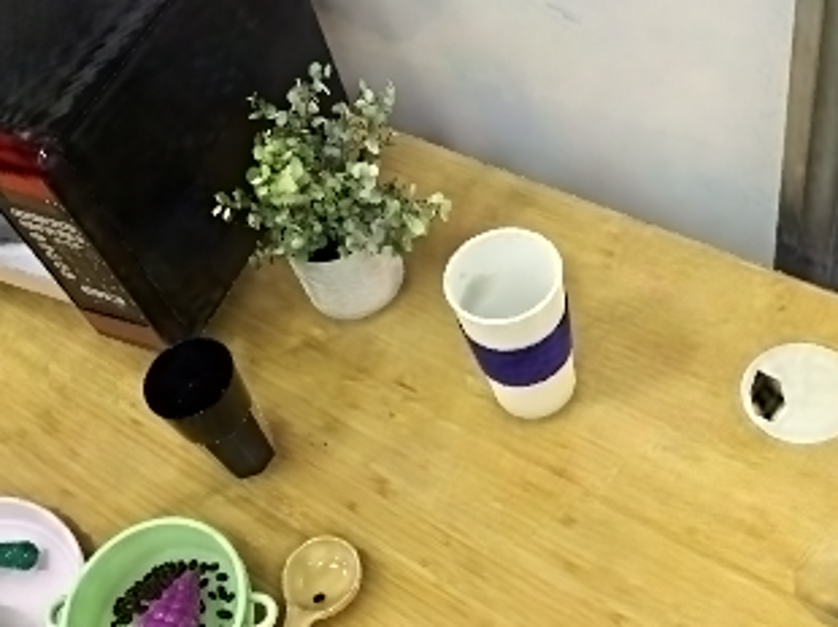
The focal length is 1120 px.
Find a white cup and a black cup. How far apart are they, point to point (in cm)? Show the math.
White cup: pixel (504, 268), depth: about 88.0 cm
Black cup: pixel (233, 441), depth: about 91.8 cm
Difference in the image plane: about 25.8 cm
Depth difference = 91.8 - 88.0 = 3.8 cm
Total distance = sqrt(difference in the image plane^2 + depth difference^2) = sqrt(25.8^2 + 3.8^2) = 26.1 cm
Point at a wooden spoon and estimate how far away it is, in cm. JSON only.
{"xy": [306, 563], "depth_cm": 90.8}
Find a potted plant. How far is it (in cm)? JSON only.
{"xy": [358, 233], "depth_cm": 88.5}
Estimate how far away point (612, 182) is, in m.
1.091
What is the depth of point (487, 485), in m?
0.913
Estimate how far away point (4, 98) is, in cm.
87.9
